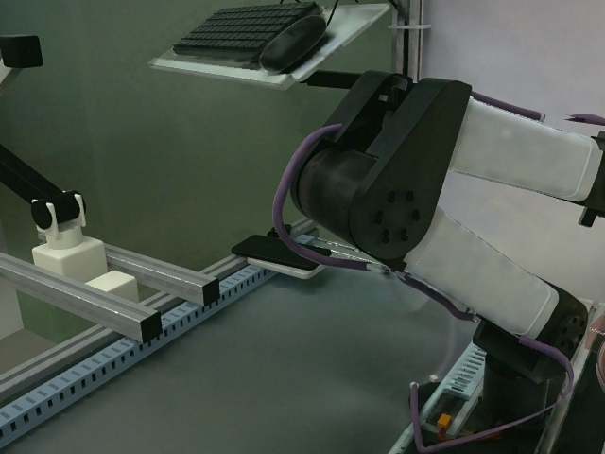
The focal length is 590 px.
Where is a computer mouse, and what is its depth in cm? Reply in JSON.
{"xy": [310, 31], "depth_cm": 75.8}
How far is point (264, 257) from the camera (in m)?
0.905
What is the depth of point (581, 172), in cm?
48.4
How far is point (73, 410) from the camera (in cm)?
64.7
